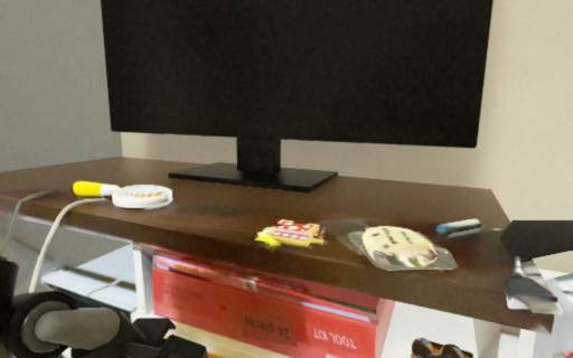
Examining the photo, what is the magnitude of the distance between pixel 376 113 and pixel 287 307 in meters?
0.37

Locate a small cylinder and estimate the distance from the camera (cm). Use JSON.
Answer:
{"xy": [453, 229], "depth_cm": 39.2}

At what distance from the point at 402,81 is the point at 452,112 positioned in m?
0.10

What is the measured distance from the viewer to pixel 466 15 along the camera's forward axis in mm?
533

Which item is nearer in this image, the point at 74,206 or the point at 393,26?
the point at 74,206

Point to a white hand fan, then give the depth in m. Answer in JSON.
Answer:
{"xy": [144, 199], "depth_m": 0.488}

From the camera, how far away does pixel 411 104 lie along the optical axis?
23.03 inches

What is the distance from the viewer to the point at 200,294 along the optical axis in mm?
446

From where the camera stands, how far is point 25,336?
288 millimetres

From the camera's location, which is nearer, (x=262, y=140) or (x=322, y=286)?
(x=322, y=286)

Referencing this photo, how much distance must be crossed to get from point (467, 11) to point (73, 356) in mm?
670

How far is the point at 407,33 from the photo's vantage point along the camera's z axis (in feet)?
1.87

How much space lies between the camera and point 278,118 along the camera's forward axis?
2.253 ft

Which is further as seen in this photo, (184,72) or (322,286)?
(184,72)

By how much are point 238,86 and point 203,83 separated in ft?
0.29

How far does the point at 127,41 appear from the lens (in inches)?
31.81

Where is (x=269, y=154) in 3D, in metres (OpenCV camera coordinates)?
(-0.035, -0.049, 0.719)

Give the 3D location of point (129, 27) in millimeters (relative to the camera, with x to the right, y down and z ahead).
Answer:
(-356, -344, 798)

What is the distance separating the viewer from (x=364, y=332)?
0.36 m
